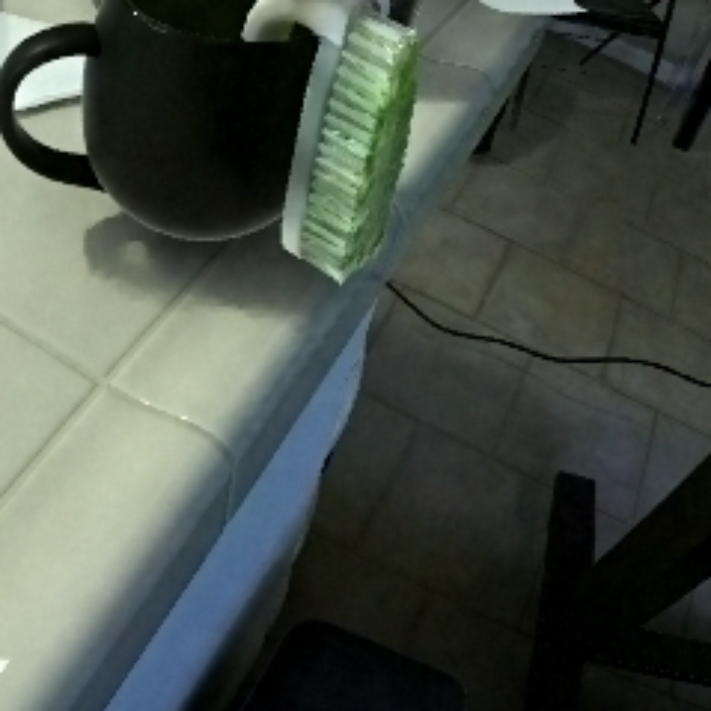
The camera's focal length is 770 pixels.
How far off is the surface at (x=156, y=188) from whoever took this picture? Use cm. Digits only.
26.7
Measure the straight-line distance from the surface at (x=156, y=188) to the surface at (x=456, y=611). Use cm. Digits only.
109.4
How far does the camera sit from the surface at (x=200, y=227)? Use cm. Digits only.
28.6
